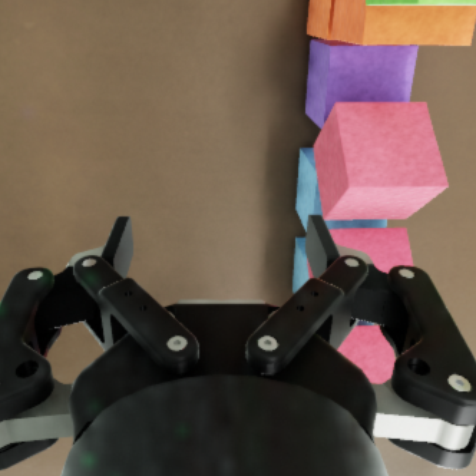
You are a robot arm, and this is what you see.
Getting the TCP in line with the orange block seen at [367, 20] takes 8.1 cm right and 9.1 cm up.
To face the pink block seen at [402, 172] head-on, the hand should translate 11.3 cm right and 0.3 cm up.
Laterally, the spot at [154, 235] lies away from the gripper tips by 6.1 cm left.
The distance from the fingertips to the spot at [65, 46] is 22.3 cm.
